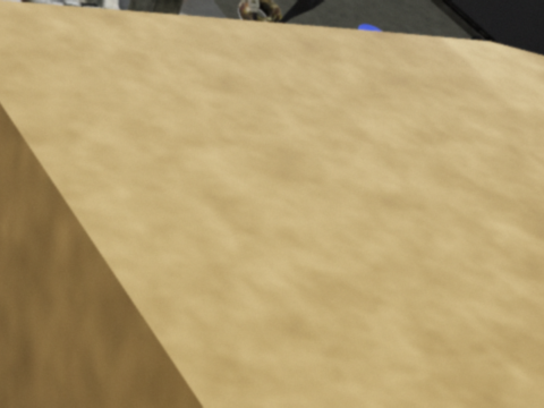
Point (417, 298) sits 29.0 inches from the camera.
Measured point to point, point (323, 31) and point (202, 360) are 16.5 inches apart.
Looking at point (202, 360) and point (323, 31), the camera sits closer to point (202, 360).
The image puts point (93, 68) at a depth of 32.9 inches.
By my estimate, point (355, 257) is 29.6 inches from the camera.
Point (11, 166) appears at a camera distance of 29.7 inches.
